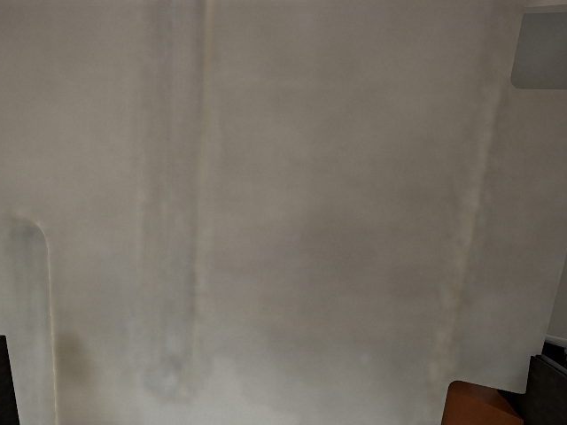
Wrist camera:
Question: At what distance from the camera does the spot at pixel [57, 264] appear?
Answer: Approximately 67 mm.

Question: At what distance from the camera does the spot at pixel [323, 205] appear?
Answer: Approximately 50 mm.

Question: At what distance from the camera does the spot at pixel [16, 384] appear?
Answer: Approximately 78 mm.

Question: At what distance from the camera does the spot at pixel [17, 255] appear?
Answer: Approximately 73 mm.

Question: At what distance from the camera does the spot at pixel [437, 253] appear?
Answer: Approximately 46 mm.

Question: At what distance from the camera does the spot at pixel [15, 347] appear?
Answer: Approximately 76 mm.

